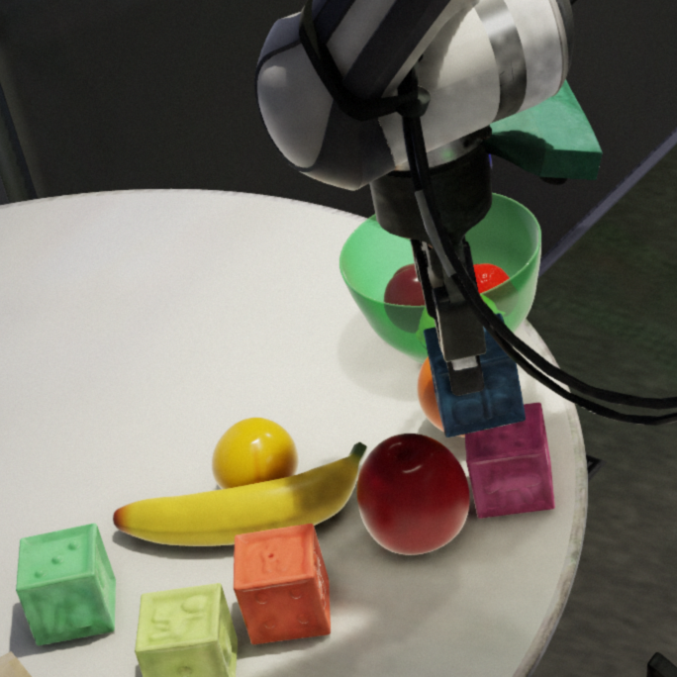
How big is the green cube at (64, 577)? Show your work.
Actual size ≈ 7.3 cm
Endpoints: (55, 531), (76, 638)
Apparent size = √((76 - 55)² + (638 - 531)²) = 109 px
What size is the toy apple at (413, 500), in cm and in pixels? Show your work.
Actual size ≈ 8.1 cm
Endpoints: (413, 433), (413, 555)
Apparent size = 555 - 433 = 122 px
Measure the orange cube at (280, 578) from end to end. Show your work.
Actual size ≈ 7.3 cm
Endpoints: (273, 528), (289, 639)
Apparent size = √((289 - 273)² + (639 - 528)²) = 112 px
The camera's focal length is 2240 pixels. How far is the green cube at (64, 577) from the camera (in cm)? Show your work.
Depth = focal length · actual size / apparent size = 2240 · 7.3 / 109 = 150.0 cm
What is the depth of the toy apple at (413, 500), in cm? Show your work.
Depth = focal length · actual size / apparent size = 2240 · 8.1 / 122 = 148.7 cm
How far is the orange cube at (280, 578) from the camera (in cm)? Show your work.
Depth = focal length · actual size / apparent size = 2240 · 7.3 / 112 = 146.0 cm
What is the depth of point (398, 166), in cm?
134.6
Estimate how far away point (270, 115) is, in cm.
121.4
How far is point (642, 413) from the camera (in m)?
3.29
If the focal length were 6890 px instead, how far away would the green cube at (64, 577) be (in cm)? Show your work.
Depth = focal length · actual size / apparent size = 6890 · 7.3 / 109 = 461.4 cm
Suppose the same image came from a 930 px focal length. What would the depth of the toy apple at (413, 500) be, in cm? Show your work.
Depth = focal length · actual size / apparent size = 930 · 8.1 / 122 = 61.7 cm
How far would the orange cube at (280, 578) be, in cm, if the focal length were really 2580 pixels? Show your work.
Depth = focal length · actual size / apparent size = 2580 · 7.3 / 112 = 168.2 cm
